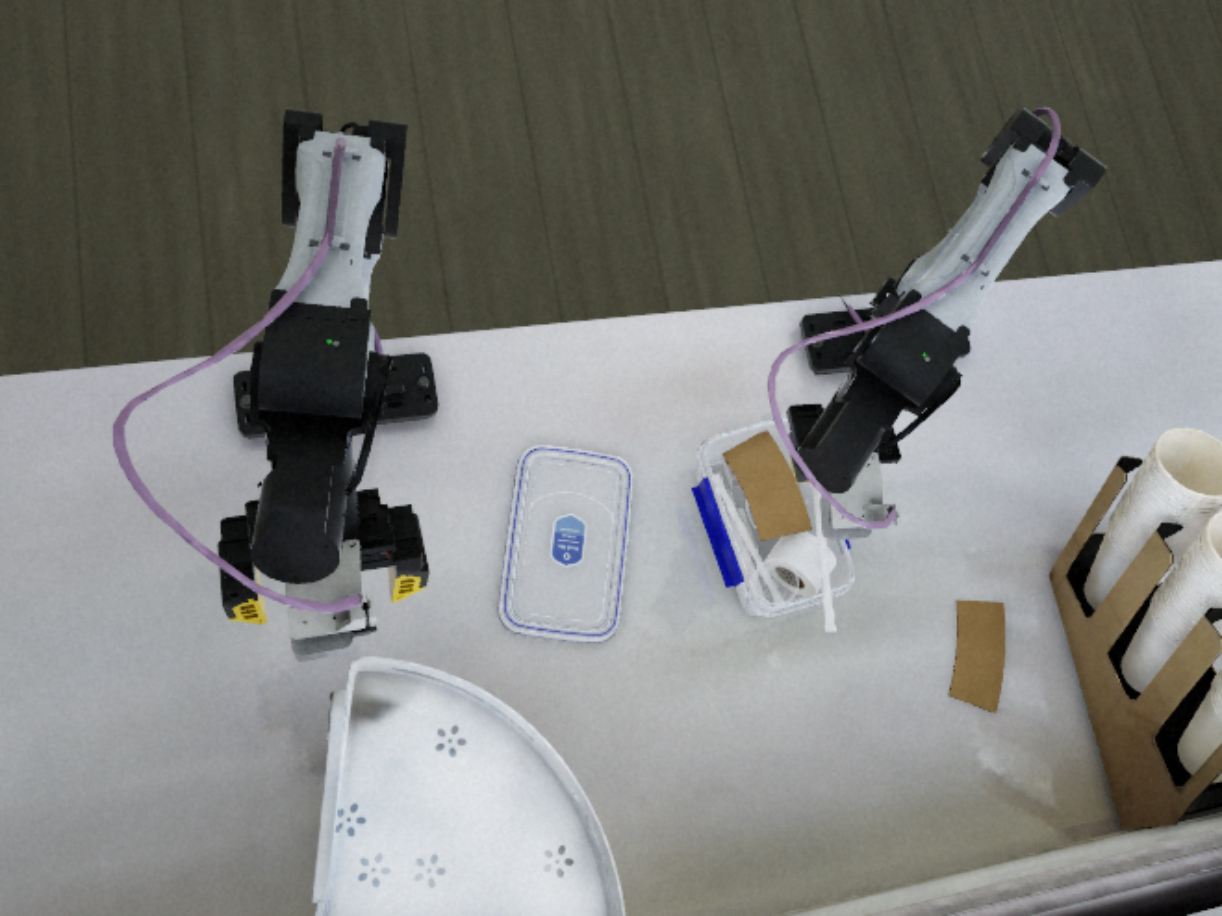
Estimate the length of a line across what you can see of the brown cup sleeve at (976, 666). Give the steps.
Physical span ≈ 11.6 cm
Opposite edges: (974, 706), (982, 600)
Span in the image = √((982 - 974)² + (706 - 600)²) = 106 px
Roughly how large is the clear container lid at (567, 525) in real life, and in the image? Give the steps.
Physical span ≈ 20.3 cm
Opposite edges: (555, 639), (576, 448)
Span in the image = √((576 - 555)² + (639 - 448)²) = 192 px
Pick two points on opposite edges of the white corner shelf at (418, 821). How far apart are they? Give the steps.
Physical span ≈ 20.9 cm
Opposite edges: (320, 821), (600, 823)
Span in the image = √((600 - 320)² + (823 - 821)²) = 280 px
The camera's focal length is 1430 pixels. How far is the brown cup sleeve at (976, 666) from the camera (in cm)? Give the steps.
Distance from the camera = focal length × physical span / span in the image = 1430 × 11.6 / 106 = 156.5 cm
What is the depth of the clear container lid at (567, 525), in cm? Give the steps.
Distance from the camera = focal length × physical span / span in the image = 1430 × 20.3 / 192 = 151.2 cm
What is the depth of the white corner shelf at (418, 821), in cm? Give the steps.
Distance from the camera = focal length × physical span / span in the image = 1430 × 20.9 / 280 = 106.7 cm
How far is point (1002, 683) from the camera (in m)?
1.563
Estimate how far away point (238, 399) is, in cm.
144.7
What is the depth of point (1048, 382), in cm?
171.4
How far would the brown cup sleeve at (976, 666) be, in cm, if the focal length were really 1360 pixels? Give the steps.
Distance from the camera = focal length × physical span / span in the image = 1360 × 11.6 / 106 = 148.8 cm
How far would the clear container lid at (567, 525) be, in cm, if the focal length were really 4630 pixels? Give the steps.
Distance from the camera = focal length × physical span / span in the image = 4630 × 20.3 / 192 = 489.5 cm
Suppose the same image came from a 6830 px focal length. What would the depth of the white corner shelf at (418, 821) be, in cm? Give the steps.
Distance from the camera = focal length × physical span / span in the image = 6830 × 20.9 / 280 = 509.8 cm
